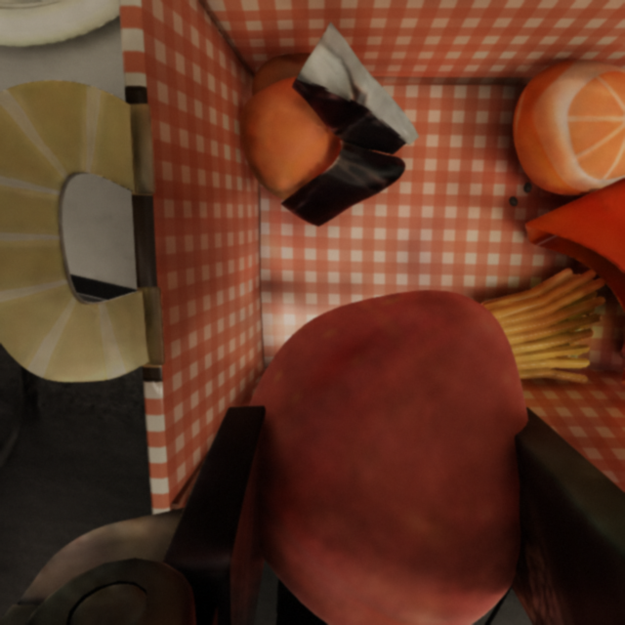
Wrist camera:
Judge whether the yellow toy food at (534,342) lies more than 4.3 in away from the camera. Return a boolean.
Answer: true
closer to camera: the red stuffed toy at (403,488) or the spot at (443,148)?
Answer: the red stuffed toy at (403,488)
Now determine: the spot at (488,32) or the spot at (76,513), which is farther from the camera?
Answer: the spot at (76,513)
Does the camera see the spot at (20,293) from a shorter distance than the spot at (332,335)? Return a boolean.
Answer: false
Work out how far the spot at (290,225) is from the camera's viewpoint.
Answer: approx. 8.5 in
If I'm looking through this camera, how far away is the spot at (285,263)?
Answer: approx. 8.6 in
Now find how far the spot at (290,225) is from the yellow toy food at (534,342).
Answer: approx. 4.8 in
